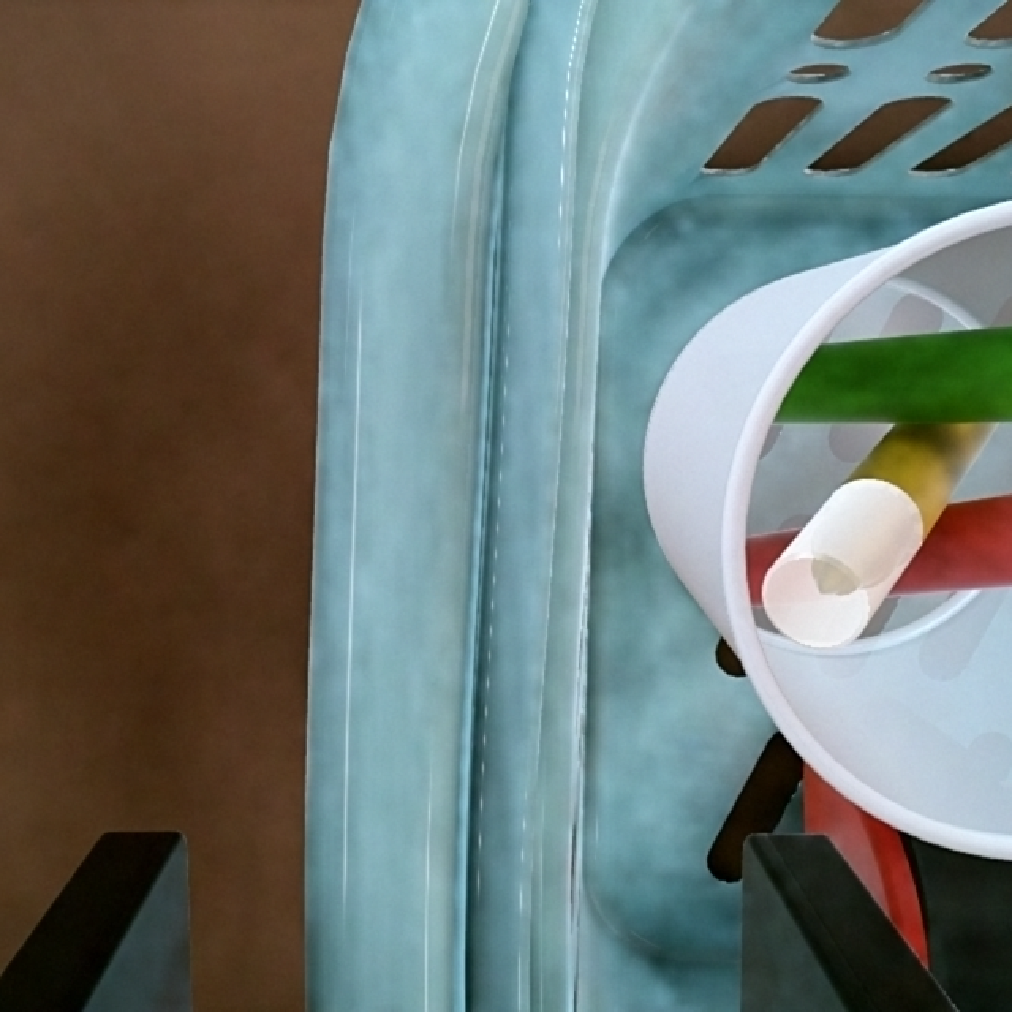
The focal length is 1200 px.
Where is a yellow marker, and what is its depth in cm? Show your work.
Position in the image: (805, 579)
Edge pixels: (836, 491), (918, 547)
Span in the image = √((918 − 836)² + (547 − 491)²) = 99 px
Physical span ≈ 1.4 cm
Distance from the camera = focal length × physical span / span in the image = 1200 × 1.4 / 99 = 17.0 cm
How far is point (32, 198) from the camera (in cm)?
25.6
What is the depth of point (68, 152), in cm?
25.4
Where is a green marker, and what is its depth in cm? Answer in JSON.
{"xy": [936, 369], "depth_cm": 18.8}
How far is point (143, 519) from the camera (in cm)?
26.4
